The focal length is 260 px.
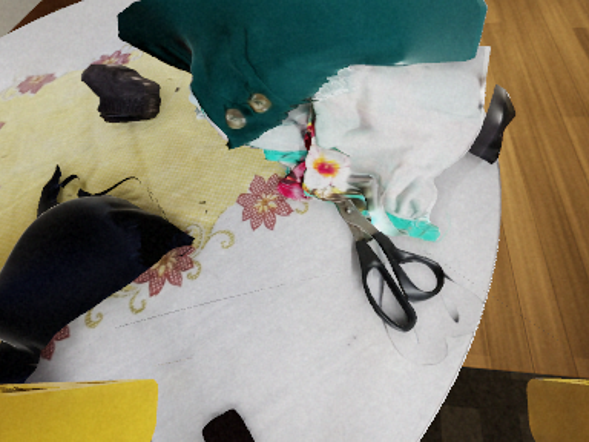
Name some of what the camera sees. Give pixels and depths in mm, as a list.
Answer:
- black handled scissors (365, 235): 250 mm
- black curved scrap (491, 132): 245 mm

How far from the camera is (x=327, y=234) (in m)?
0.265

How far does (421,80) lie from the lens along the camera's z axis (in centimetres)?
21.8

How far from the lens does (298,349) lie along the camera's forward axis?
0.225m

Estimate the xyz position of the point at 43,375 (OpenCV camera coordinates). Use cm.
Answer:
(-21.6, 13.6, 26.8)

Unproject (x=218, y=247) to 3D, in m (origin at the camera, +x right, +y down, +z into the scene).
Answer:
(-0.074, 0.028, 0.286)

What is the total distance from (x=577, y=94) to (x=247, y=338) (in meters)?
1.792

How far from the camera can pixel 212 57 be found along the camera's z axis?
23.0 centimetres

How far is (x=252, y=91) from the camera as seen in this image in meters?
0.230

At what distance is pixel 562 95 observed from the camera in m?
1.106

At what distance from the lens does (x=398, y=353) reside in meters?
0.205

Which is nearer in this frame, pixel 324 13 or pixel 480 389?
pixel 324 13

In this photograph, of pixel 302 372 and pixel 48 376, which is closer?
pixel 302 372

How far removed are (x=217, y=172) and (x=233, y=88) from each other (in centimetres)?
12.0

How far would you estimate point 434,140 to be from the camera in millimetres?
234

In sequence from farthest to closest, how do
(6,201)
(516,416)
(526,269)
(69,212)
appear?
(526,269) > (516,416) > (6,201) > (69,212)

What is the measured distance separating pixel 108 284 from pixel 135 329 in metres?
0.055

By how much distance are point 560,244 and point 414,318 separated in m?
1.086
